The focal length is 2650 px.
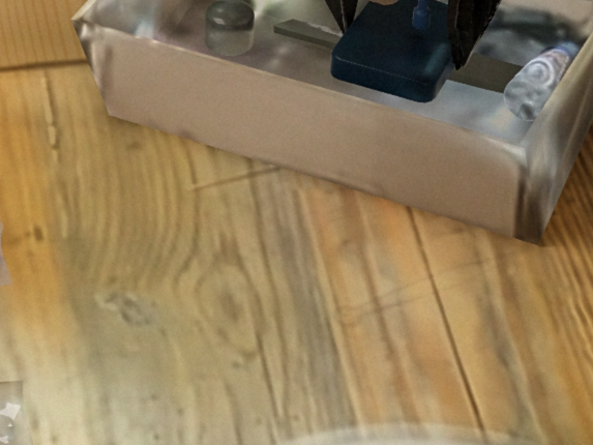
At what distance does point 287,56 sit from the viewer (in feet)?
3.872

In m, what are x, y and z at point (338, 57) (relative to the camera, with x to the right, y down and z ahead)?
(0.017, -0.068, 1.085)

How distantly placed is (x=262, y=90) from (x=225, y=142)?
3.7 centimetres

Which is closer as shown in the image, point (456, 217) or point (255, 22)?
point (456, 217)

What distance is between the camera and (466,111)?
3.792 feet

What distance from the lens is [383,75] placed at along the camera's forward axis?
1080 mm

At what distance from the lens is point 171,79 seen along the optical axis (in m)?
1.119

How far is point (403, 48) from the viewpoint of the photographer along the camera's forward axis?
1.092m

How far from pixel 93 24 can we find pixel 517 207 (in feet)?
0.645

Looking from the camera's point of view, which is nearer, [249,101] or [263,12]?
[249,101]

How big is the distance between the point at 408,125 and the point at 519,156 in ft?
0.158

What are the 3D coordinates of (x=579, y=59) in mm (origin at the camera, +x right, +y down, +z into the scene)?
(117, -67, 1096)

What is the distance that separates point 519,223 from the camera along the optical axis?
3.566 ft

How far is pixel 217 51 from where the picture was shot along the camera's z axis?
1177 mm

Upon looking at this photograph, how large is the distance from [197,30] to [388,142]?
0.469 ft

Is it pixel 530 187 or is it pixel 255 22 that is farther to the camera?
pixel 255 22

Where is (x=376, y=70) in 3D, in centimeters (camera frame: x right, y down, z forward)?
(3.2, -6.2, 108.0)

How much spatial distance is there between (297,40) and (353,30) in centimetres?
9.4

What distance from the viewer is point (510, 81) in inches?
44.74

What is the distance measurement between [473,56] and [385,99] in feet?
0.140

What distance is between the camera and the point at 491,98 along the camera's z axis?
3.818 ft
